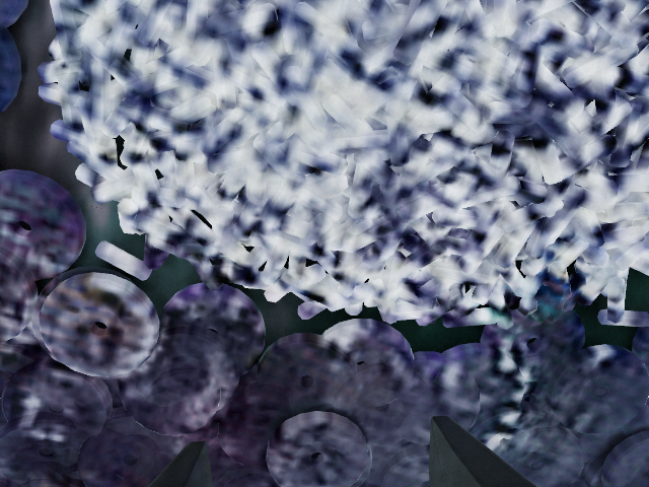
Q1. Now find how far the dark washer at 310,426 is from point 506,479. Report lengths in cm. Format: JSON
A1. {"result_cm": 4.4}

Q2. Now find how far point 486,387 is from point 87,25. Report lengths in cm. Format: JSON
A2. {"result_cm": 9.4}

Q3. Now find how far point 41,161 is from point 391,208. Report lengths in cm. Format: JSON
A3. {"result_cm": 5.9}

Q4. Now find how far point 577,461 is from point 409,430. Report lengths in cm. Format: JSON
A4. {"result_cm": 3.7}

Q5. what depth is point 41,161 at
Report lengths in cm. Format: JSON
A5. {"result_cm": 10.1}

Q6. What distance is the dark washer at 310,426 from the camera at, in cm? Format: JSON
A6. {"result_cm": 11.4}

